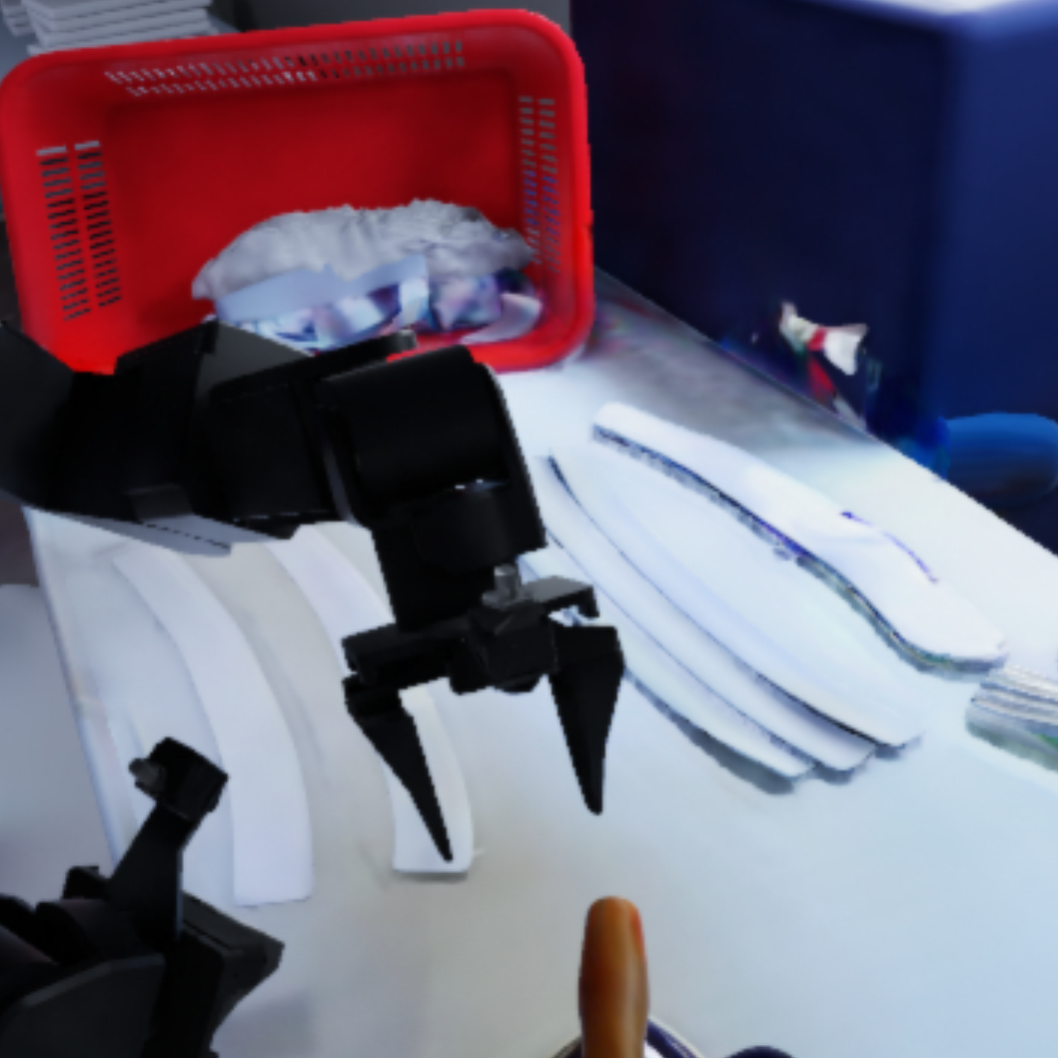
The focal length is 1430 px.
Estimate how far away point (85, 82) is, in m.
1.469
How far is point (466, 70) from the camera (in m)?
1.568
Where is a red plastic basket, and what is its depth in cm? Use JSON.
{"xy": [211, 148], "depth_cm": 161.4}
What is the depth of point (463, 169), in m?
1.609
